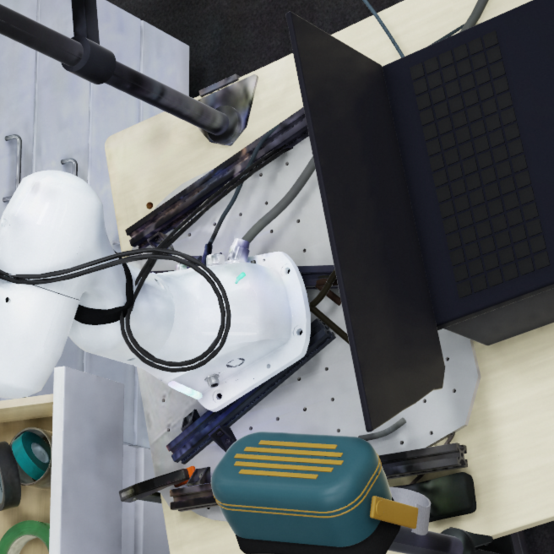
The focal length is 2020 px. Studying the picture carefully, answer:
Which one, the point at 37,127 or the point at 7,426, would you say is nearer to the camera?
the point at 7,426

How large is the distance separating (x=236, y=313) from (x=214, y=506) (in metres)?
0.261

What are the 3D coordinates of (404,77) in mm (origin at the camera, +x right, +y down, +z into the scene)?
(145, -226, 2288)

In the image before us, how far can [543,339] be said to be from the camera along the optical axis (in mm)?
2299

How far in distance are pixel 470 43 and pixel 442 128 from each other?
0.329 ft

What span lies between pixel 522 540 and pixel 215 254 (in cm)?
95.5

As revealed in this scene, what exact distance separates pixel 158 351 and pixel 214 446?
207mm

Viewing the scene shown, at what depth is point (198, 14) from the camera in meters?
3.829

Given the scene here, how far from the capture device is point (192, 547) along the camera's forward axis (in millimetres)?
2501

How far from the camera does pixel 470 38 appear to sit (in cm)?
225.1

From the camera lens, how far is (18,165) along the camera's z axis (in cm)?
314.8

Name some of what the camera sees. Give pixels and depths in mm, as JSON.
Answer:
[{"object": "teal tape roll", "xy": [31, 452], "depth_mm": 2803}, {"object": "teal rounded box", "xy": [329, 477], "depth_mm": 1964}, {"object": "laptop", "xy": [448, 166], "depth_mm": 2232}]

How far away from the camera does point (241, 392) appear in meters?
2.439

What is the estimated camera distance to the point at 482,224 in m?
2.191

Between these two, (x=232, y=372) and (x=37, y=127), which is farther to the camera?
(x=37, y=127)

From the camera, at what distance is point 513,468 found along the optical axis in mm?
2284

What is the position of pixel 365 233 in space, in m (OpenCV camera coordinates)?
(0.093, -0.046, 2.121)

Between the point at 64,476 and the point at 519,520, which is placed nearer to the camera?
the point at 519,520
